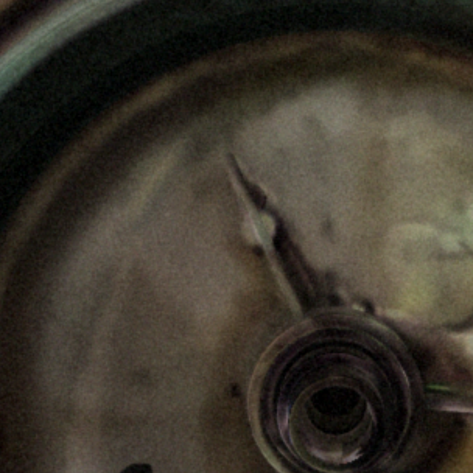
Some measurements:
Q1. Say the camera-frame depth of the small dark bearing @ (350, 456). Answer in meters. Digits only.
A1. 0.136

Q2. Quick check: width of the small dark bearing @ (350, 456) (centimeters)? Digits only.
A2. 2.5

